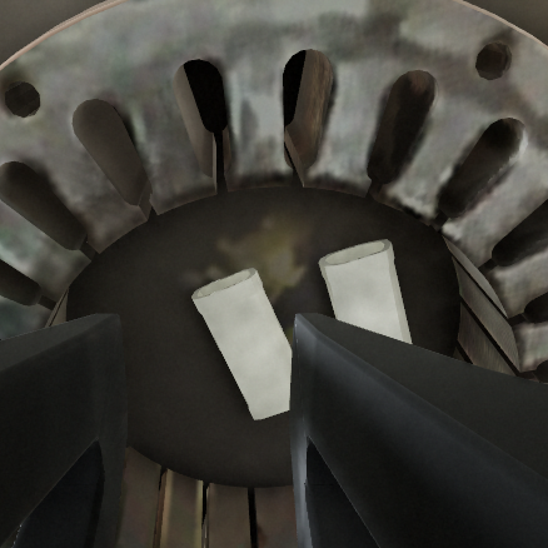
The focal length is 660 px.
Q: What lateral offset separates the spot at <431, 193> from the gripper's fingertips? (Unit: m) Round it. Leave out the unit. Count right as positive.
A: 0.03
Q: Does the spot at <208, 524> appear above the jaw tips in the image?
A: No
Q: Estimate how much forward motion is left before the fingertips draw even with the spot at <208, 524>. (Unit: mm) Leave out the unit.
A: 40
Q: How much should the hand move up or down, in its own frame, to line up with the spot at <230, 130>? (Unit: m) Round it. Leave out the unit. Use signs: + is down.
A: -0.02
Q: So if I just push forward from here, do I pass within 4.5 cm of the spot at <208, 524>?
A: No
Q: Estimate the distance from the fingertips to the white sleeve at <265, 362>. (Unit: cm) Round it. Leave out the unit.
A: 6
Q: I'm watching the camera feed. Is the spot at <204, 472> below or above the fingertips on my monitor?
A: Below
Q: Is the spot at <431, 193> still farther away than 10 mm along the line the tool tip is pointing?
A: Yes
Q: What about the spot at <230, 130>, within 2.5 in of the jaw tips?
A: Yes
